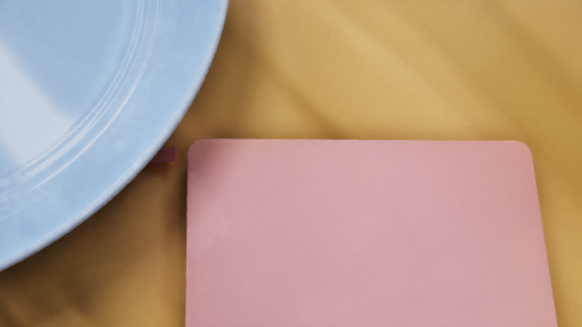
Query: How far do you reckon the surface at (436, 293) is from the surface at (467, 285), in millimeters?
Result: 13 millimeters
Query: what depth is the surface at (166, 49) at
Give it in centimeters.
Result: 22 centimeters
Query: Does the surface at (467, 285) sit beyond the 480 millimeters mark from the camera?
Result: no
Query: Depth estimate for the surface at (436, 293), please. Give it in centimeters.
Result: 21 centimeters
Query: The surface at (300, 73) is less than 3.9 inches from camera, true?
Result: no
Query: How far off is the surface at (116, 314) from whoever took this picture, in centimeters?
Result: 20 centimeters
